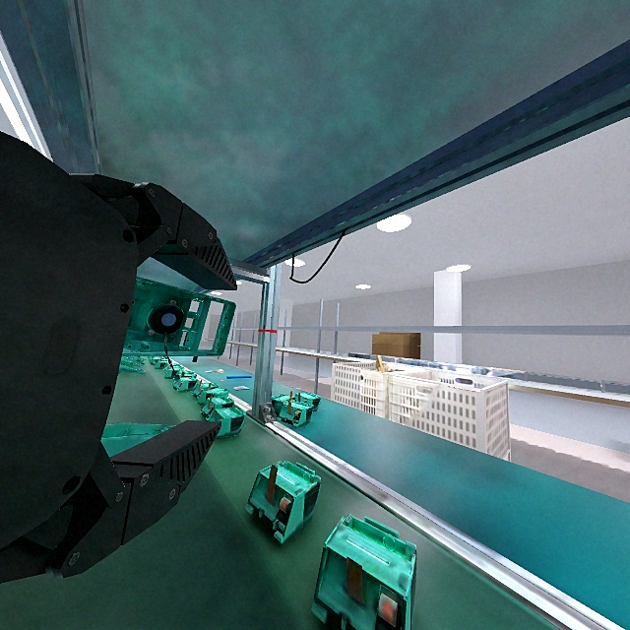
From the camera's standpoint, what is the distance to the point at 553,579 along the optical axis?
0.727 ft

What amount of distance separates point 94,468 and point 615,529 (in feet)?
1.91

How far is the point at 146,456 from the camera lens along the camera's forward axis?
0.350 feet

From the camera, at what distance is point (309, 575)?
0.710 feet

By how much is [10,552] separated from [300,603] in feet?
0.80

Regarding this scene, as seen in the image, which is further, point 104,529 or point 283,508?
point 283,508

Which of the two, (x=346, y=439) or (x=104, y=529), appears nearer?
(x=104, y=529)

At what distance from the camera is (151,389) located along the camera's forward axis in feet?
2.86

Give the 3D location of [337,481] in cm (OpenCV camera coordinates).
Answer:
(3.7, 28.1, 36.5)

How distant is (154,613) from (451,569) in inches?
11.21

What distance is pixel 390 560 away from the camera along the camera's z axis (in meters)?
0.19

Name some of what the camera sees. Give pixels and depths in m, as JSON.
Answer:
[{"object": "green housing", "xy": [150, 325], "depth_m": 0.242}, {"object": "green module", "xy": [361, 557], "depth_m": 0.191}]

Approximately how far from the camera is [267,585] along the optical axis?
20.5 centimetres

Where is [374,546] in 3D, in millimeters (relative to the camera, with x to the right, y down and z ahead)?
(56, 216, 202)

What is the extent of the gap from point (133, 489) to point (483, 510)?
1.447 ft

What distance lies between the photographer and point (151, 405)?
2.250ft

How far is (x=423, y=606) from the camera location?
196mm

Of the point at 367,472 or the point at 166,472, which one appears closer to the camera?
the point at 166,472
